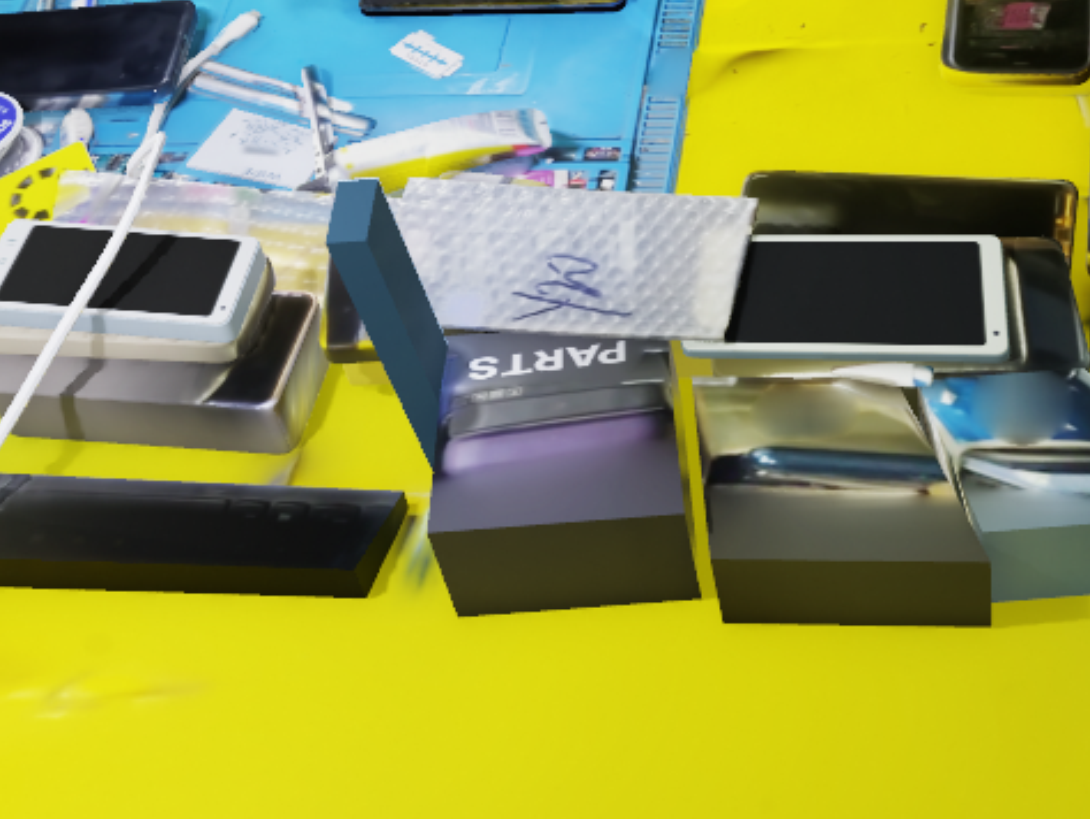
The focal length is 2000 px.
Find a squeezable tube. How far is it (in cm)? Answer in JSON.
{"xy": [470, 148], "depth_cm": 109.0}
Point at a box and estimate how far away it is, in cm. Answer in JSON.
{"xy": [851, 541], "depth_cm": 85.4}
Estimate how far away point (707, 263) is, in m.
0.961
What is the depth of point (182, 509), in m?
0.932
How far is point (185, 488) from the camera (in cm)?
94.4
